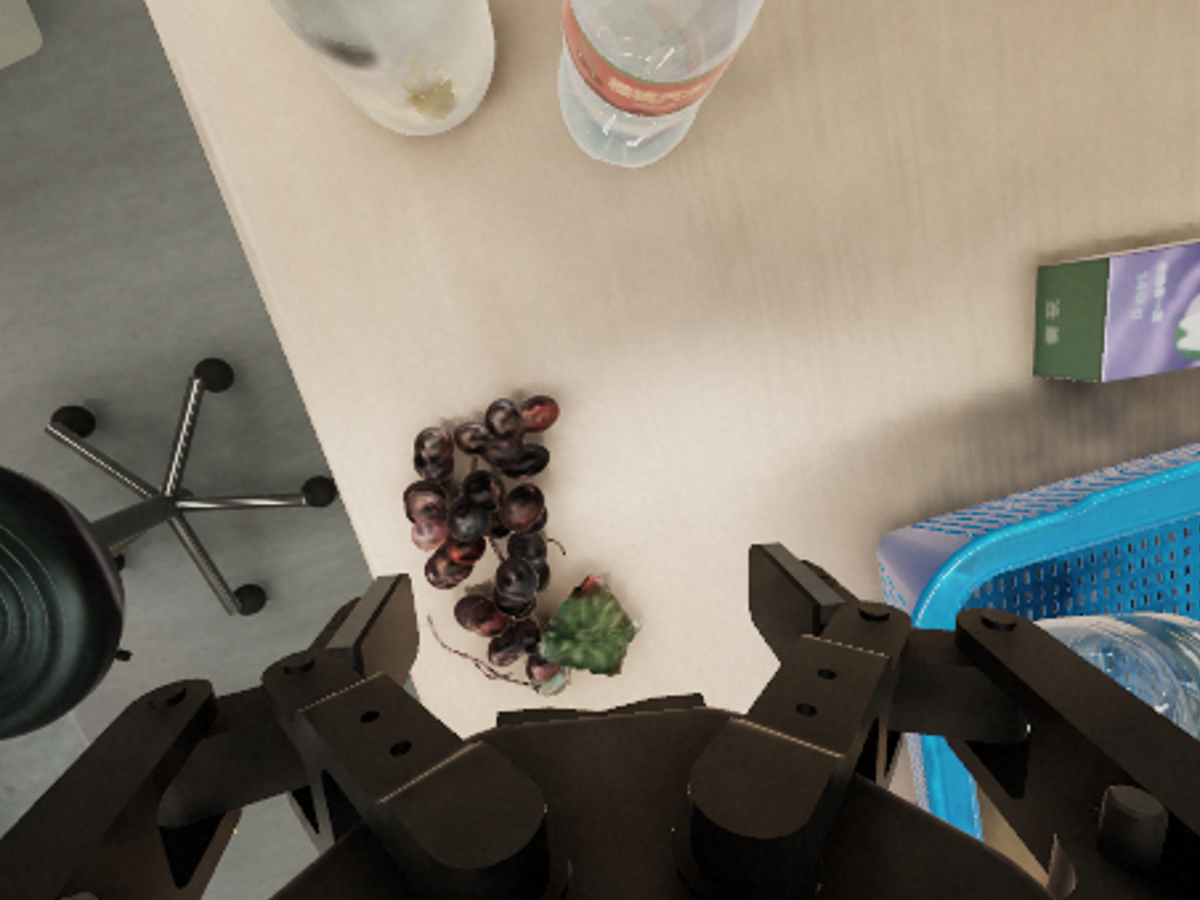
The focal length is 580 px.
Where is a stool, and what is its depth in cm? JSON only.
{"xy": [38, 635], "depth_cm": 59.6}
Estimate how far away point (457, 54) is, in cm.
20.6
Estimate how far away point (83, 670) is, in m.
0.606
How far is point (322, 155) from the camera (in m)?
0.259
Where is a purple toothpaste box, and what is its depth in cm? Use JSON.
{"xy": [1196, 298], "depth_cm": 25.5}
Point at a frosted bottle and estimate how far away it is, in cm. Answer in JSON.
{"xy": [415, 65], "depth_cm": 19.3}
